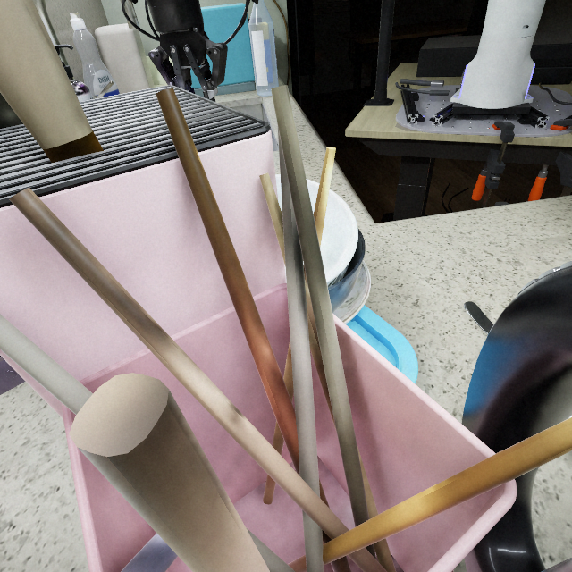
How much is the distance from the spot at <105, 165> to the chopstick at <386, 527>? (Unit: centimeters)
=> 13.0 centimeters
Based on this photo, what's the distance between the spot at <156, 160> and the spot at <206, 144>? (Unit: centimeters)
=> 1.4 centimeters
Estimate depth: the chopstick at <386, 527>. (Unit: centimeters)
=> 10.6 centimeters
